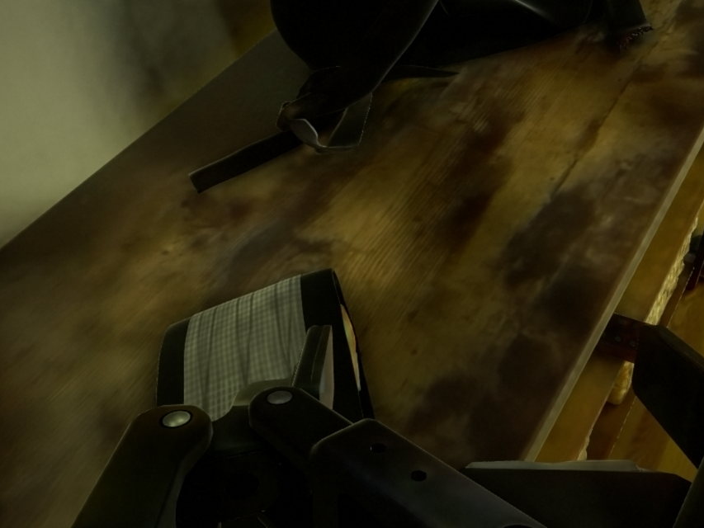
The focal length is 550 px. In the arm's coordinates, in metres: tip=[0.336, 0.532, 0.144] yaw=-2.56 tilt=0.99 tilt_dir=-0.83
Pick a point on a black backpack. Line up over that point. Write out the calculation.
Black backpack: at (455, 29)
Where the gripper would land: (496, 421)
Offset right in the image: about 0.009 m, ignoring height (the point only appears left of the landing spot because of the viewpoint)
Offset up in the image: about 0.261 m
Image right, in the arm's axes = (cos(yaw), sin(yaw)) = (cos(-2.56), sin(-2.56)) = (-0.836, -0.549)
Image up, in the arm's axes = (-sin(yaw), cos(yaw)) = (0.549, -0.836)
Move = offset right * image right + offset up * image up = 0.009 * (-0.836, -0.549) + 0.261 * (0.549, -0.836) = (0.136, -0.223) m
Goal = tip + move = (0.336, 0.532) + (0.136, -0.223) = (0.472, 0.309) m
Distance to move = sqrt(0.136^2 + (-0.223)^2) = 0.261 m
Lined up before moving (within 0.02 m)? 0.261 >= 0.02, so no
